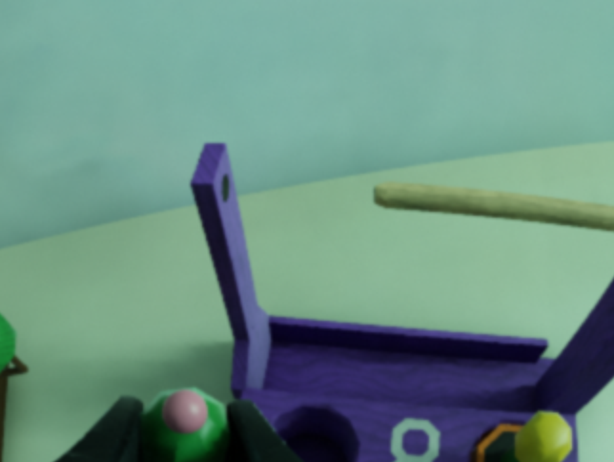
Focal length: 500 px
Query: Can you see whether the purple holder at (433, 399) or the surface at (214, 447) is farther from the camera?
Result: The purple holder at (433, 399)
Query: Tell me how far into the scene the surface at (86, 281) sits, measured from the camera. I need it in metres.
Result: Around 0.351 m
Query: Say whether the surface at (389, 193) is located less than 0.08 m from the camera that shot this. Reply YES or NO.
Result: NO
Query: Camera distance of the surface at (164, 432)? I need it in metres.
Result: Around 0.096 m
